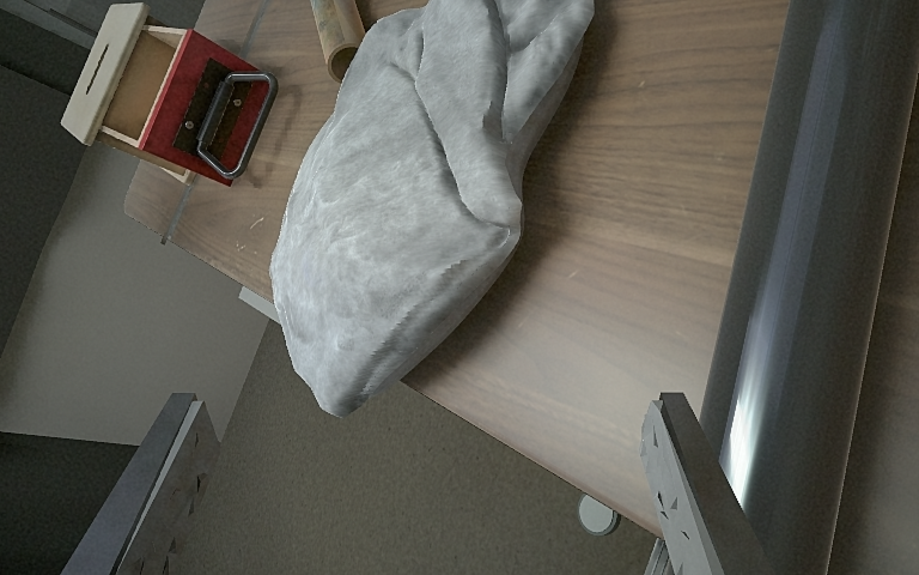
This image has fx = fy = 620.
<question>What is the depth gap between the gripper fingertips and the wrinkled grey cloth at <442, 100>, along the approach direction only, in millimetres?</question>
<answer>246 mm.</answer>
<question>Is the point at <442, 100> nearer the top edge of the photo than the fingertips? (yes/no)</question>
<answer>Yes.</answer>
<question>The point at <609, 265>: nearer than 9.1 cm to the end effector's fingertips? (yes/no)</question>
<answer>No.</answer>
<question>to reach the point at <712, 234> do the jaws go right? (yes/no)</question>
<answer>Yes.</answer>
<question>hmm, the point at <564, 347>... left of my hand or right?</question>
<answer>Right.</answer>
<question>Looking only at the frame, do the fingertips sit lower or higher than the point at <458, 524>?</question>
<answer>Higher.</answer>
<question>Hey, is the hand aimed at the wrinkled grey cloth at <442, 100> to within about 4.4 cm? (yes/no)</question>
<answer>Yes.</answer>
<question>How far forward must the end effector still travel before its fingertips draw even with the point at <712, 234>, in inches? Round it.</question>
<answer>5 in.</answer>
